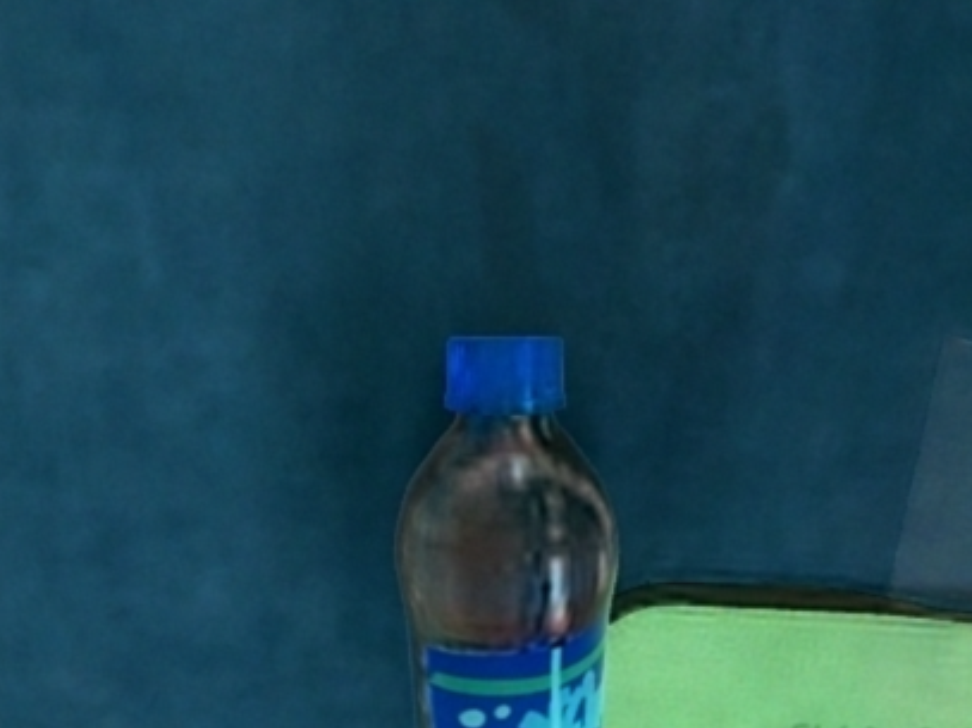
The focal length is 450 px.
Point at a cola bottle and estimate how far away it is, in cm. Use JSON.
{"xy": [512, 621], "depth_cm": 9.4}
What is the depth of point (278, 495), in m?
0.15
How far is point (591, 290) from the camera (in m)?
0.14
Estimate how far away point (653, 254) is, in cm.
13.9
